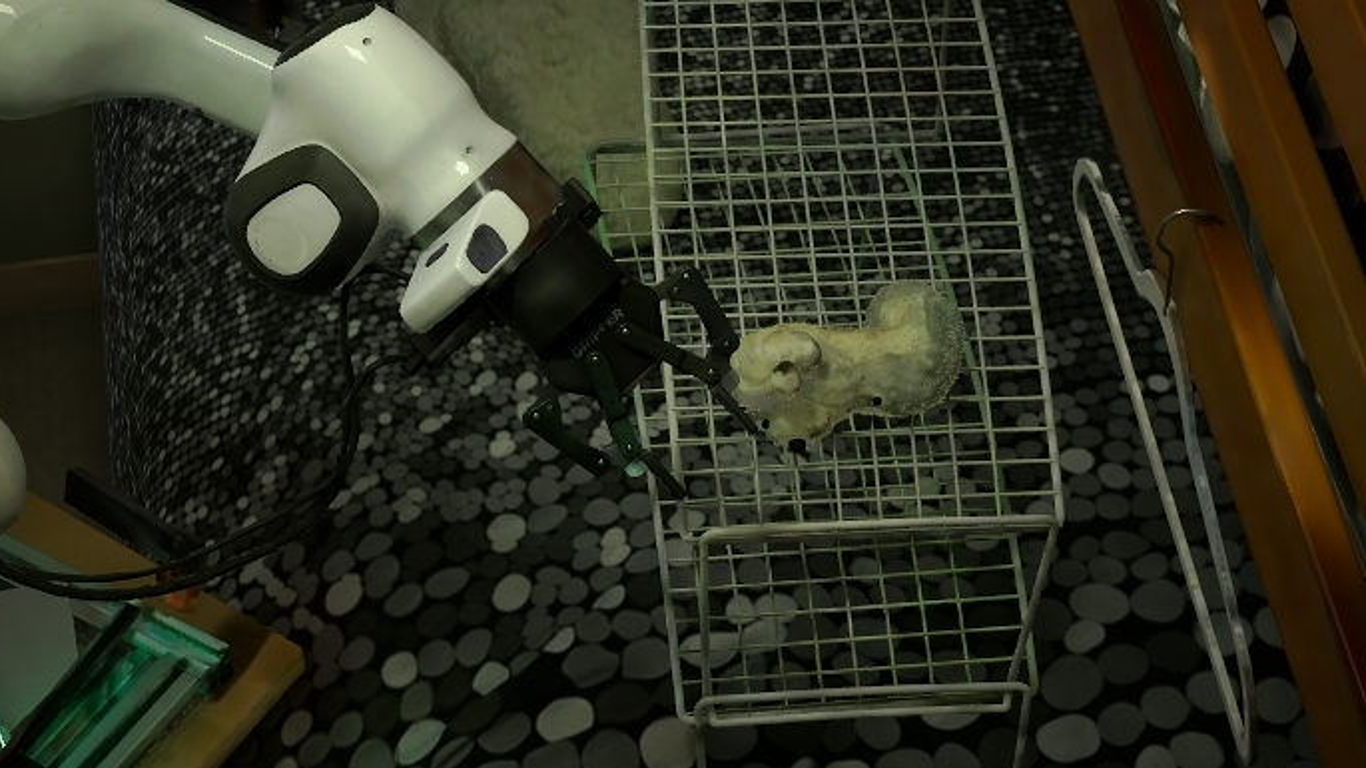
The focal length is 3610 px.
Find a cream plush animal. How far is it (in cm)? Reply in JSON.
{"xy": [816, 393], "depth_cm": 232.3}
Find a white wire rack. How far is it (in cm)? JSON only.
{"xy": [774, 529], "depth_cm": 230.2}
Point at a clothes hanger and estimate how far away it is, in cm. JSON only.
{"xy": [1169, 318], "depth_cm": 203.0}
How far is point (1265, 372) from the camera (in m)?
1.891
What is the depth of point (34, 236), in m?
3.952
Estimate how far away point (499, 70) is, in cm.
306.6
